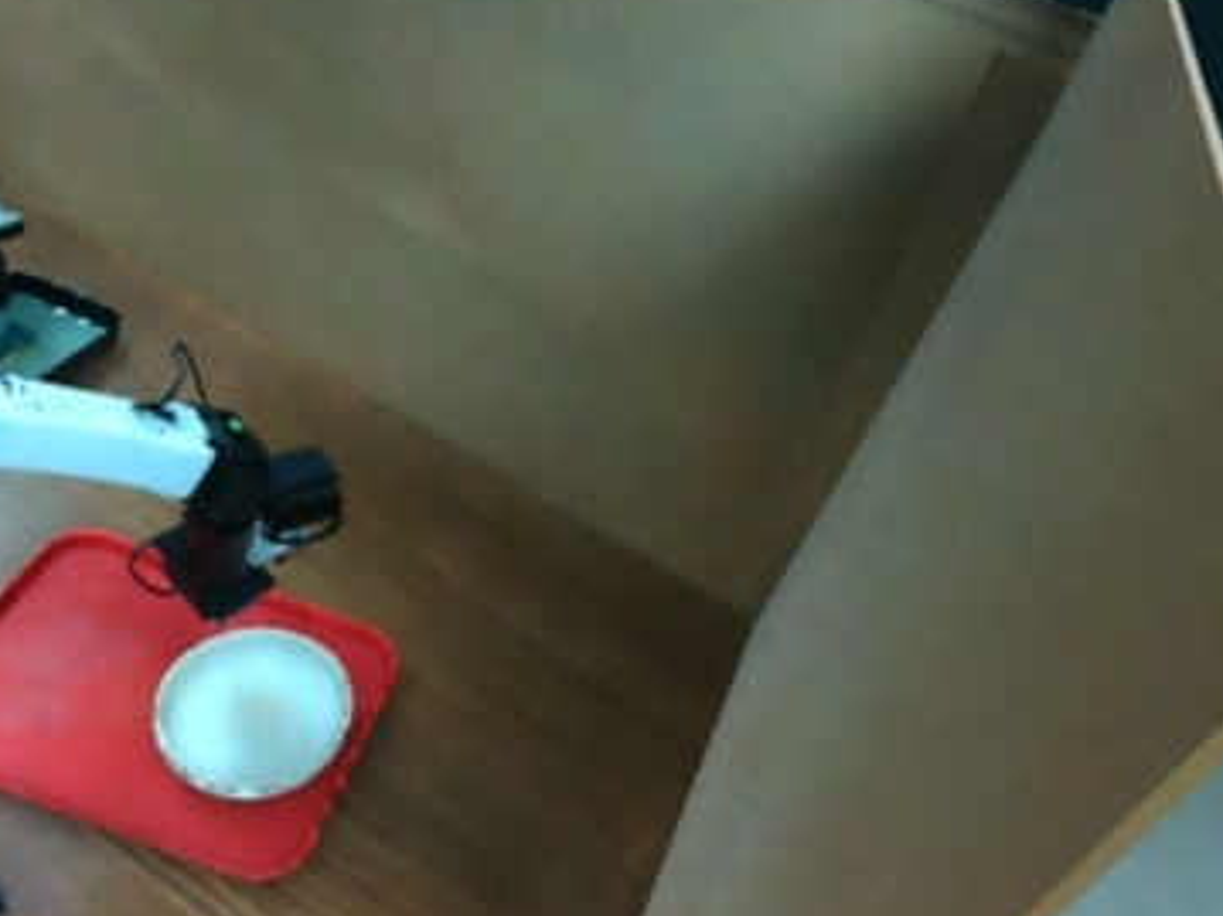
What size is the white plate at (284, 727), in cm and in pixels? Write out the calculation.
Physical span ≈ 18.3 cm
Opposite edges: (157, 709), (350, 709)
Apparent span = 350 - 157 = 193 px
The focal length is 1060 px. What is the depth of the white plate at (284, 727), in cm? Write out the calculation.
Distance from the camera = focal length · physical span / apparent span = 1060 · 18.3 / 193 = 100.5 cm
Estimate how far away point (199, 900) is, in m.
0.92
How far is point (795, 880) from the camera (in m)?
0.50
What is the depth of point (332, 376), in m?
1.52
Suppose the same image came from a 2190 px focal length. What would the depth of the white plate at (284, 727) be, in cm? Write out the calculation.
Distance from the camera = focal length · physical span / apparent span = 2190 · 18.3 / 193 = 207.7 cm
